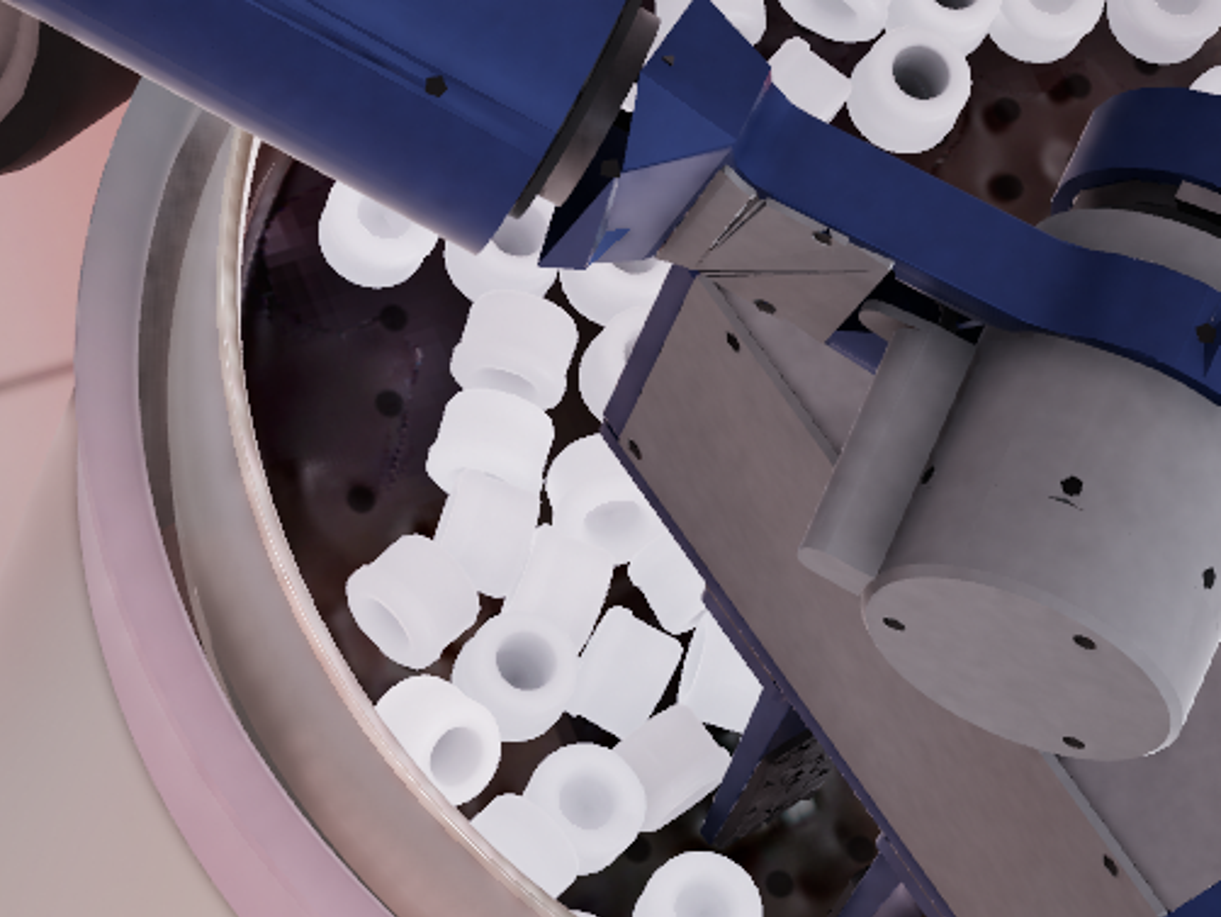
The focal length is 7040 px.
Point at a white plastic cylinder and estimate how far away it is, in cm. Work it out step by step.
Position in the image: (504, 424)
Endpoints: (438, 433), (547, 459)
Apparent size = sqrt((547 - 438)^2 + (459 - 433)^2) = 112 px
Physical size: about 2.3 cm
Distance from the camera = focal length * physical size / apparent size = 7040 * 2.3 / 112 = 144.6 cm
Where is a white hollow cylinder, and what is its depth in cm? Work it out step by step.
Position in the image: (409, 582)
Endpoints: (375, 559), (452, 640)
Apparent size = sqrt((452 - 375)^2 + (640 - 559)^2) = 112 px
Physical size: about 2.2 cm
Distance from the camera = focal length * physical size / apparent size = 7040 * 2.2 / 112 = 138.3 cm
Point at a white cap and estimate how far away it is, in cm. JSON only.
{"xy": [901, 83], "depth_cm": 149.0}
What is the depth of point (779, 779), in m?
1.386
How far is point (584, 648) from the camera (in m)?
1.434
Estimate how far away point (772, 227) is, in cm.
109.5
